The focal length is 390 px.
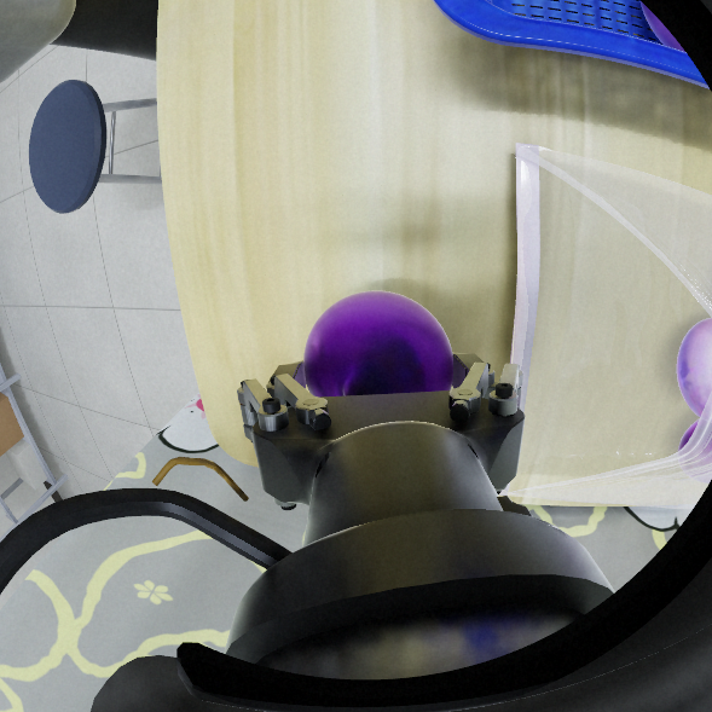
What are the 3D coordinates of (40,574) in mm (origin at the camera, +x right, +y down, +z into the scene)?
(-314, 217, 247)

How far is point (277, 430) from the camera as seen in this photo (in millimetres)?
121

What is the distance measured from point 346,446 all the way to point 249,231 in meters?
0.241

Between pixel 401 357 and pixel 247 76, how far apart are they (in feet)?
0.780

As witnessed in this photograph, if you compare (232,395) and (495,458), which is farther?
(232,395)

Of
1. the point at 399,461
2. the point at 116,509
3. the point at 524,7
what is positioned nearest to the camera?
the point at 116,509

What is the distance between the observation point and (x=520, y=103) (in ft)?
0.642

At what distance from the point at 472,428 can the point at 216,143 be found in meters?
0.278

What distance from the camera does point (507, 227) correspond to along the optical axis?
0.236 m

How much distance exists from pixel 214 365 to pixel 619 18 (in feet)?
1.443

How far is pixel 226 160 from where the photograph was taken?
0.262 m

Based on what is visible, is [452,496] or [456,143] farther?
[456,143]

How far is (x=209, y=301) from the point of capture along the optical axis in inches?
12.75

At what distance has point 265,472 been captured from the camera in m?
0.122

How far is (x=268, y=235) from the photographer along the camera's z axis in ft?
0.926

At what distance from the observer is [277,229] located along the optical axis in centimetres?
27.8

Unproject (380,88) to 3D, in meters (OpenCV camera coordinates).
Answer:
(0.016, -0.178, 0.214)

